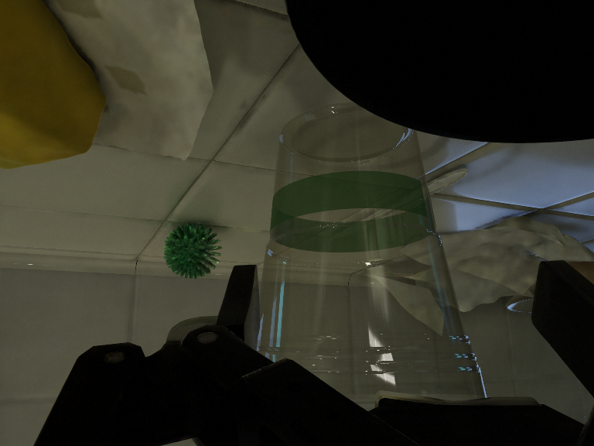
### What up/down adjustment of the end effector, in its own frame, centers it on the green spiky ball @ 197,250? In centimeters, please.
down 5.9 cm

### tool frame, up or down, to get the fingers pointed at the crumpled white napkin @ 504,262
down

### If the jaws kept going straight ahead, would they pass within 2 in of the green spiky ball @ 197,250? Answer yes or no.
no

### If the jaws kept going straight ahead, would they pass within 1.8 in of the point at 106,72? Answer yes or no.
no

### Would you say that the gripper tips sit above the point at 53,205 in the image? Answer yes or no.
no

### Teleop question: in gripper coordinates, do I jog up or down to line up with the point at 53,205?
down

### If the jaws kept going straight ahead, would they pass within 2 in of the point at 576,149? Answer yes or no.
no

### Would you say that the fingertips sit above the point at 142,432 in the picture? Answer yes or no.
yes

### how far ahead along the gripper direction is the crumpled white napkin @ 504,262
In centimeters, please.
23.0 cm

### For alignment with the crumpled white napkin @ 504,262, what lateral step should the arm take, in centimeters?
right 13.7 cm

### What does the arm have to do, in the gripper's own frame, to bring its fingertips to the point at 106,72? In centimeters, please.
left 8.9 cm, up 6.3 cm, forward 1.2 cm

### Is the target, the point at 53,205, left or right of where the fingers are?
left

